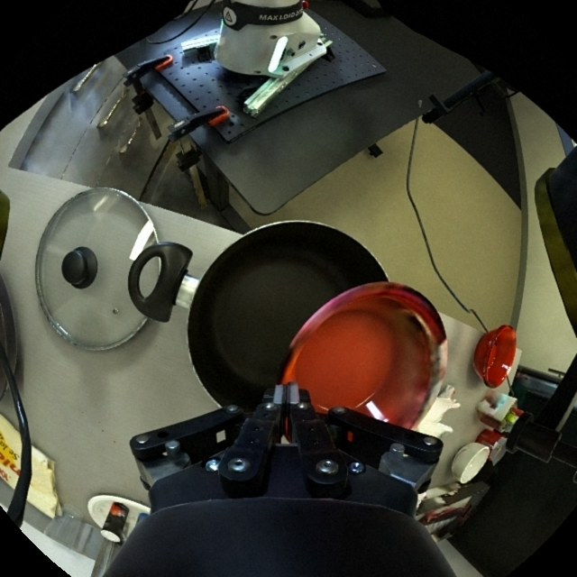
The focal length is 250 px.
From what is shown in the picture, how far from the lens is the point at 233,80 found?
339mm

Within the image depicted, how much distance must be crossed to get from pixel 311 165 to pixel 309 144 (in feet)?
0.141

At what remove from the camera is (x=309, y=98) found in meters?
0.373

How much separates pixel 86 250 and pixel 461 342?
0.721 metres

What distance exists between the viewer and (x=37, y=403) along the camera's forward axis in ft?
0.861

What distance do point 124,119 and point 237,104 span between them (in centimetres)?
63.5

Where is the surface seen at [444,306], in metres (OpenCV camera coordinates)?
(1.155, 0.130, 1.585)

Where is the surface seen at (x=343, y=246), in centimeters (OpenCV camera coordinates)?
(6.9, -5.3, 30.6)

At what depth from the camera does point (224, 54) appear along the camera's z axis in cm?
27.7

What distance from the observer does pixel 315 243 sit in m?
0.342

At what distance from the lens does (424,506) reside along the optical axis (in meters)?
0.395

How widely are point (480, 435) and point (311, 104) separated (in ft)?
3.210

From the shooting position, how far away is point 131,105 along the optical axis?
0.598m

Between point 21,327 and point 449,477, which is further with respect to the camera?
point 449,477

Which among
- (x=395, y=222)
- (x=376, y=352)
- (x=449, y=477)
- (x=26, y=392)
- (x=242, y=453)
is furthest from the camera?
(x=395, y=222)

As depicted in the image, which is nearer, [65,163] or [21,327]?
[21,327]

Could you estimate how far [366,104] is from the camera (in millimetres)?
412
